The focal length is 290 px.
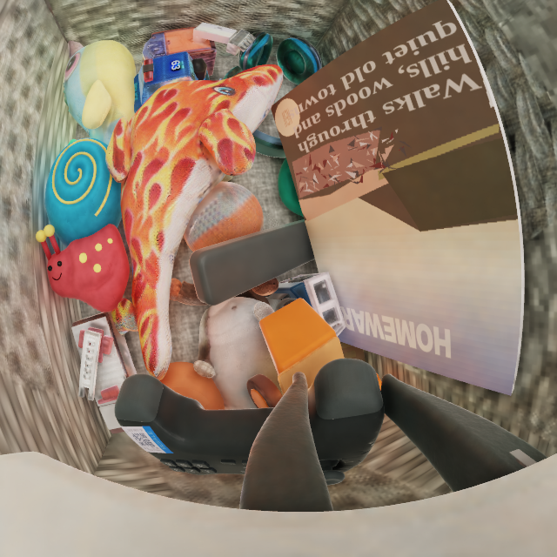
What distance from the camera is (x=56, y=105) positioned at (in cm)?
19.9

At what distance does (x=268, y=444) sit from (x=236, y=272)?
168 millimetres

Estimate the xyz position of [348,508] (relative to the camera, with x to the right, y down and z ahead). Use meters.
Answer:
(0.047, 0.156, 0.148)

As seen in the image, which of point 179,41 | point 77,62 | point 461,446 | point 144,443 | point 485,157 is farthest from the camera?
point 179,41

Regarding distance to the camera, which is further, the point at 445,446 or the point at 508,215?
the point at 508,215

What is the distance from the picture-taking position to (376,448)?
0.672ft

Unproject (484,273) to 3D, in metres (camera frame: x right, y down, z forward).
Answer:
(0.130, -0.003, 0.149)

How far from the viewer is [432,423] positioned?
0.286ft

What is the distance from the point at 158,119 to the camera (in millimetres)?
192

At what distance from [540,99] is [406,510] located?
213mm

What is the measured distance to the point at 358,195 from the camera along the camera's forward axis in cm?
21.7

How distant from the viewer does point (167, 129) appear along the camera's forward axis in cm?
19.2

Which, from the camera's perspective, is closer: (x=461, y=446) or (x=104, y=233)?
(x=461, y=446)

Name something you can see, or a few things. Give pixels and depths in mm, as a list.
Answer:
- dark grey rectangular box (267,256): 252 mm
- magazine (375,147): 185 mm
- flame patterned plush toy (171,172): 200 mm

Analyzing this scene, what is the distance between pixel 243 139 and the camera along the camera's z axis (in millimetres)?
191

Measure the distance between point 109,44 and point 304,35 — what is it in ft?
0.793

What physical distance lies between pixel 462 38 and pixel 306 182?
18.7 centimetres

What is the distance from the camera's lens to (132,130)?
0.193 meters
